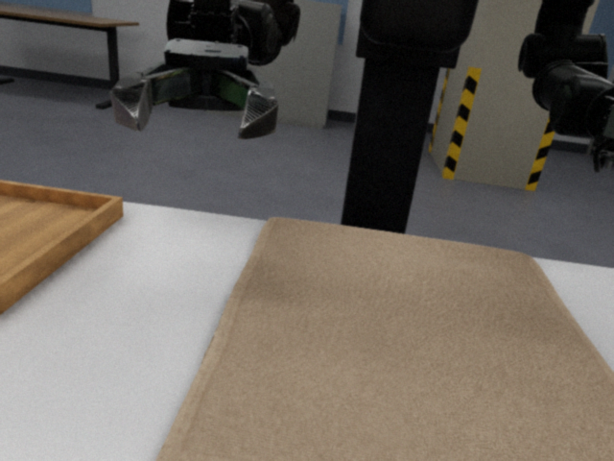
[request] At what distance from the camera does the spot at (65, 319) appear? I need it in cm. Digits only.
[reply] 38.6
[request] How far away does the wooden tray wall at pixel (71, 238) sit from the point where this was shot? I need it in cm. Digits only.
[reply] 47.0
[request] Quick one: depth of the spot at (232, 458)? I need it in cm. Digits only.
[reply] 27.5
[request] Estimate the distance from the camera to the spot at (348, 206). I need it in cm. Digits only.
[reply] 105.6
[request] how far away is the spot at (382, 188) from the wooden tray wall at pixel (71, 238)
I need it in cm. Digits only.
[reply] 69.8
